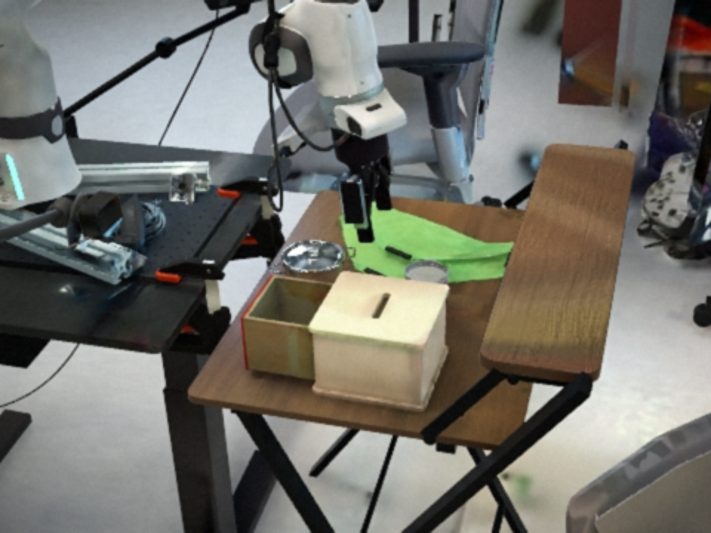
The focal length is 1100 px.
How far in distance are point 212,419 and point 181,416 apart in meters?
0.058

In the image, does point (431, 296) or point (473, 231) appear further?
point (473, 231)

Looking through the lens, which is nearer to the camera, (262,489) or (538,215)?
(538,215)

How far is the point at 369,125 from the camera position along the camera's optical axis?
1.405 metres

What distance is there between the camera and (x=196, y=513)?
2054 mm

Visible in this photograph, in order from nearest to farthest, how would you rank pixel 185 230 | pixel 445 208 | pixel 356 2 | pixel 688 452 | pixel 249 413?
pixel 688 452 < pixel 356 2 < pixel 249 413 < pixel 185 230 < pixel 445 208

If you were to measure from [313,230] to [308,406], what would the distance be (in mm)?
480

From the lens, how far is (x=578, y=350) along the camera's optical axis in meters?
1.321

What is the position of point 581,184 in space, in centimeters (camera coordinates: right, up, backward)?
(34.7, 12.6, -169.7)

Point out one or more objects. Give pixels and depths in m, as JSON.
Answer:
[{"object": "wooden box", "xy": [347, 348], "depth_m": 1.419}, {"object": "silver lid", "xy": [329, 256], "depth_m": 1.713}]

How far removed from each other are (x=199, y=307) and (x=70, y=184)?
30.8 cm

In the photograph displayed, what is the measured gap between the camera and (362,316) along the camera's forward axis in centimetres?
143.5

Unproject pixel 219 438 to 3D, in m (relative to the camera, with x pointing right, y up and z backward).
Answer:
(-0.248, -0.316, -2.008)

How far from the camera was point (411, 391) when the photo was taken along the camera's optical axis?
4.669ft

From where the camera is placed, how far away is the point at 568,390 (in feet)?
4.200

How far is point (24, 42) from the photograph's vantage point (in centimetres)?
160.5

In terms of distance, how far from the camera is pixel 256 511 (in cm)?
224.9

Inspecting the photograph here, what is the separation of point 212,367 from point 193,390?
54 mm
